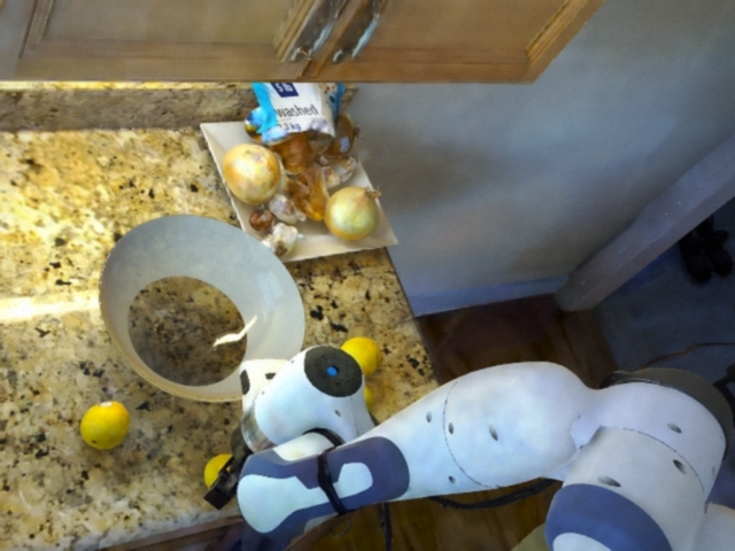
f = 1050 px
### Less than 0.7 metres between the lens and the white garlic at (281,246)? Return a boolean.
false

### Range to the onion at (246,170)? (Unit: meters) Digits only.
1.61

### depth from camera for the bowl at (178,310)
(Unit: meters) Digits only.
1.53

